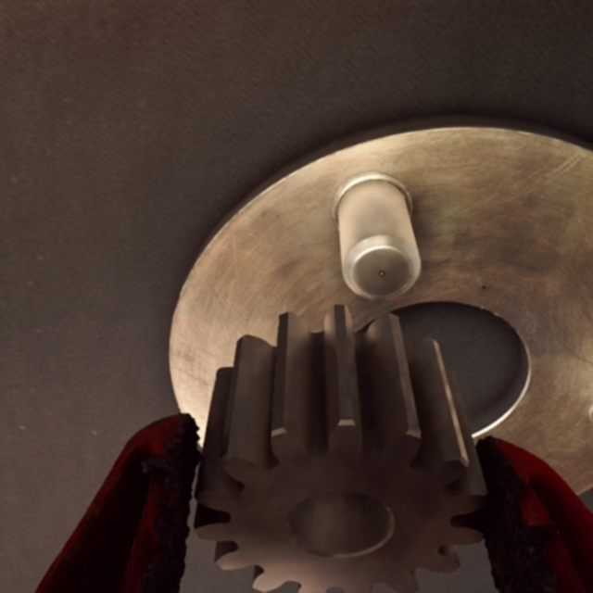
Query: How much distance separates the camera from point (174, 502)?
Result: It's about 7.4 centimetres away.
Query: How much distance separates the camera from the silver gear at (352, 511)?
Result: It's about 10.1 centimetres away.
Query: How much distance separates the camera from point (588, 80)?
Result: It's about 13.0 centimetres away.
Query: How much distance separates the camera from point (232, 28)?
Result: It's about 12.6 centimetres away.
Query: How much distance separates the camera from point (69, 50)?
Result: It's about 12.9 centimetres away.
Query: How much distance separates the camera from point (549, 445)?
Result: It's about 18.1 centimetres away.
